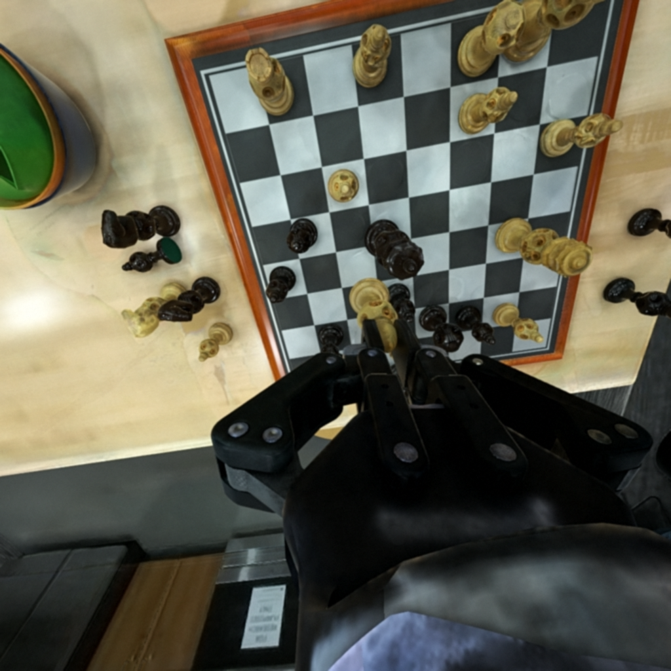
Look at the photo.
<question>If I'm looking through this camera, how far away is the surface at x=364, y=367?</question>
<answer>0.116 meters</answer>
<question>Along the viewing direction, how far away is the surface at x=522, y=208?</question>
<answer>0.296 meters</answer>
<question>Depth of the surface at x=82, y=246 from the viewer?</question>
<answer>0.327 meters</answer>
